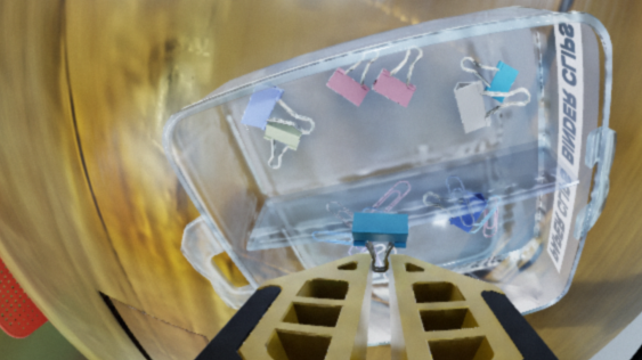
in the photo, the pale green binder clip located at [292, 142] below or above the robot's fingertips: above
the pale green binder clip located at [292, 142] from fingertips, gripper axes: left 3.8 cm, up 2.2 cm, forward 4.6 cm
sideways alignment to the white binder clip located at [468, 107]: right 3.4 cm
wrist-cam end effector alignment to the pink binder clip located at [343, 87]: left 1.5 cm, up 4.7 cm
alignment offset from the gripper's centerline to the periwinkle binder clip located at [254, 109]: left 5.1 cm, up 3.9 cm
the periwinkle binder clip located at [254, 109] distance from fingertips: 7.7 cm
